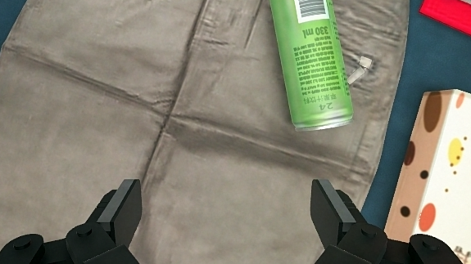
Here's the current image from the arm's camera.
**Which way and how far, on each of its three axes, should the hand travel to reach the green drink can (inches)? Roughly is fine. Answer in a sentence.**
To land the fingertips on the green drink can, translate the gripper 3 inches to the right, 3 inches up and 5 inches forward.

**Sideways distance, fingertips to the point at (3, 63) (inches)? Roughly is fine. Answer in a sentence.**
For the fingers to line up with the point at (3, 63), the hand should shift 9 inches to the left.

